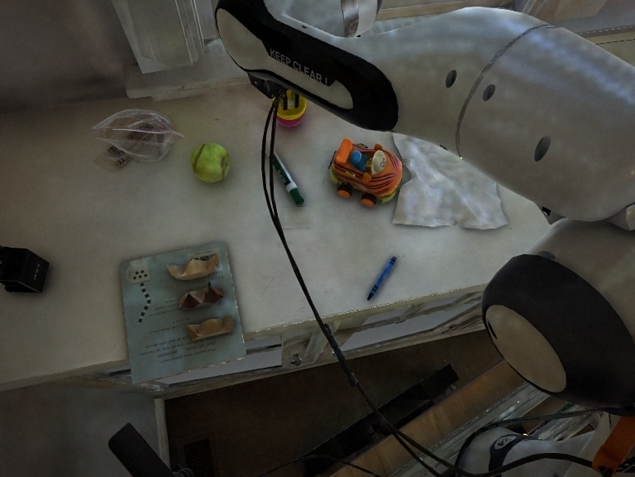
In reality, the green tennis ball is 6.2 cm wide.
